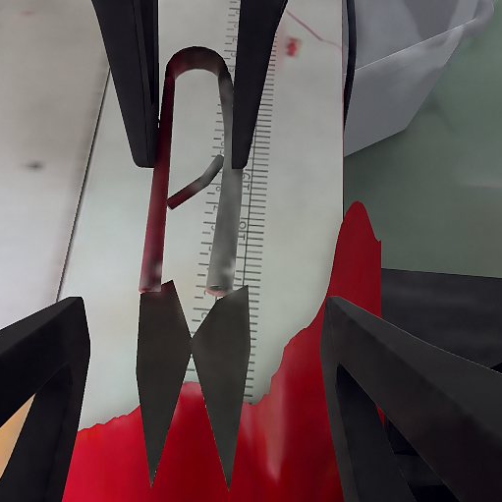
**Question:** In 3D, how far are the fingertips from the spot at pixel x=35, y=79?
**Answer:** 20.2 centimeters.

